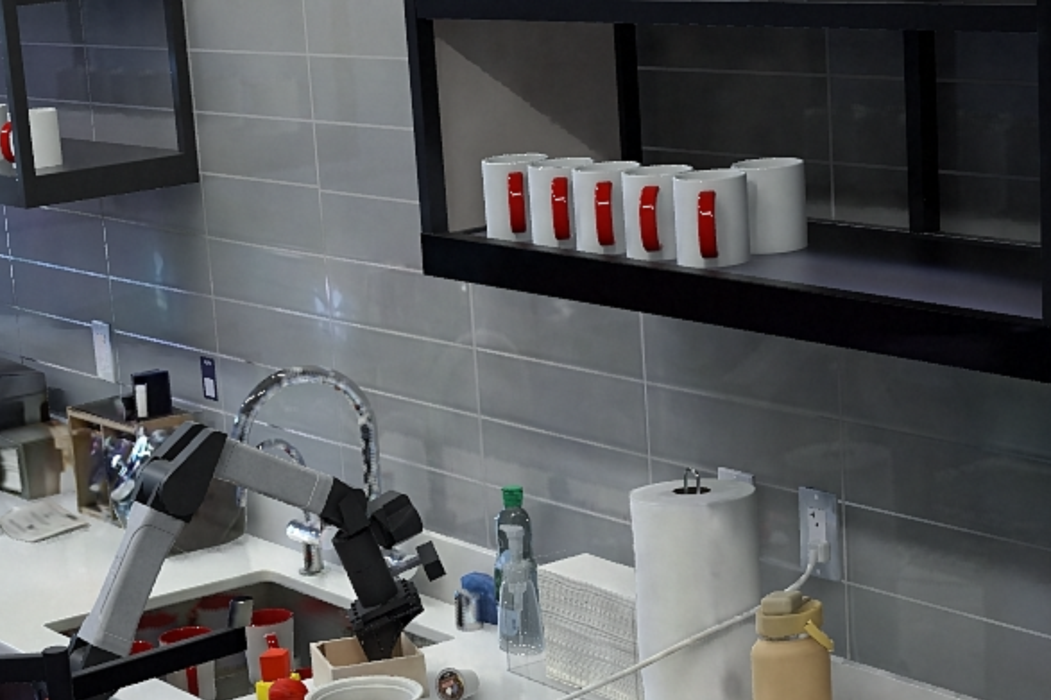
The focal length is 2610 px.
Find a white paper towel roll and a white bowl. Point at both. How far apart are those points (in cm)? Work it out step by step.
White paper towel roll: pixel (715, 555), depth ≈ 321.6 cm
White bowl: pixel (317, 699), depth ≈ 345.7 cm
Difference in the image plane ≈ 53.3 cm
Depth difference = 345.7 - 321.6 = 24.1 cm
Distance = sqrt(difference in the image plane^2 + depth difference^2) = sqrt(53.3^2 + 24.1^2) = 58.5 cm
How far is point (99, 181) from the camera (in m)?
4.342
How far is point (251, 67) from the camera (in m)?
4.221
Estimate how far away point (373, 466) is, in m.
4.022
